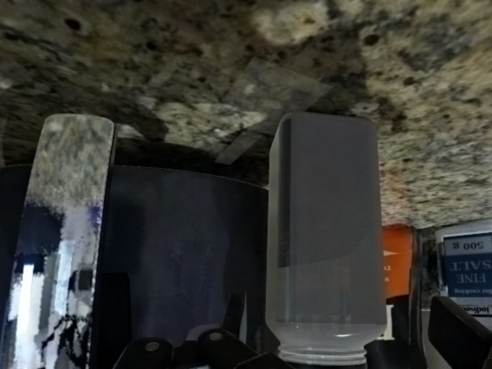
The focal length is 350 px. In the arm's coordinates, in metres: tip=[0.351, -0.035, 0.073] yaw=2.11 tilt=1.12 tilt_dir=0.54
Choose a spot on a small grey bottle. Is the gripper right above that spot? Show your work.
Small grey bottle: at (311, 254)
Going straight down, the gripper lands at: (330, 106)
Offset right in the picture ≈ -0.010 m
Offset up in the picture ≈ -0.002 m
Picture right, in the arm's axes = (cos(yaw), sin(yaw)) = (cos(2.11), sin(2.11)) = (-0.513, 0.858)
Picture up, in the arm's axes = (-sin(yaw), cos(yaw)) = (-0.858, -0.513)
Move = offset right × picture right + offset up × picture up = -0.010 × (-0.513, 0.858) + (-0.002) × (-0.858, -0.513) = (0.007, -0.008) m
Goal = tip + move = (0.351, -0.035) + (0.007, -0.008) = (0.358, -0.043) m
Length of the move = √(0.007² + (-0.008)²) = 0.011 m
Lined up (within 0.02 m)? 0.011 < 0.02, so yes
